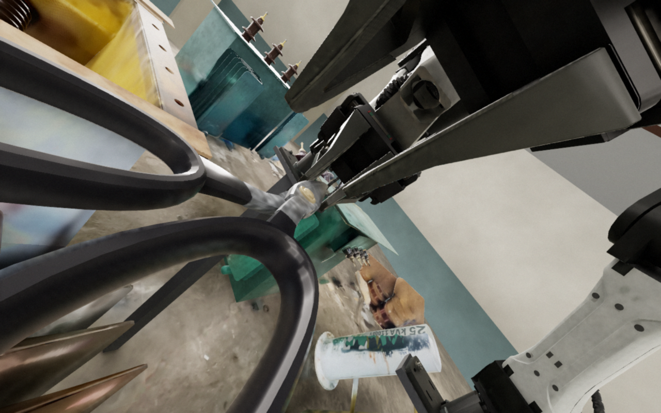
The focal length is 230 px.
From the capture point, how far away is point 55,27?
1.245ft

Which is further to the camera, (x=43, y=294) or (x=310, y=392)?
(x=310, y=392)

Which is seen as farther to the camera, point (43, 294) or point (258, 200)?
point (258, 200)

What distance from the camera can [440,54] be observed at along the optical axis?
0.378 feet

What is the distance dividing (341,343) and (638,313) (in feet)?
4.100

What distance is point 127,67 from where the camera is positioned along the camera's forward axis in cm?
32.2

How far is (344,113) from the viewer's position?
23.2cm

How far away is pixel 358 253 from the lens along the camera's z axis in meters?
1.385

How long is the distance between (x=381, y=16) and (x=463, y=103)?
0.237 feet

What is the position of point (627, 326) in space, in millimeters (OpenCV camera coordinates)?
(268, 108, 208)

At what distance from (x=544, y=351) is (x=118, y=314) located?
1.278m

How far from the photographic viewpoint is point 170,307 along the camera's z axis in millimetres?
1069

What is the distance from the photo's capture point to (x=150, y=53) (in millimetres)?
296

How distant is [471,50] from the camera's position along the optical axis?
0.099 meters

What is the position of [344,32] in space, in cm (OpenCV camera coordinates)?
(0.5, -5.7, 7.5)

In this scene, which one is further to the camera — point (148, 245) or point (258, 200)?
point (258, 200)

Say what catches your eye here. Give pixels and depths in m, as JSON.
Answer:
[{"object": "shears", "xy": [56, 272], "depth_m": 0.026}, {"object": "white cylindrical tank", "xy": [375, 355], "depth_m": 1.122}]

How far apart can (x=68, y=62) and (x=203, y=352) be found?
1254 mm
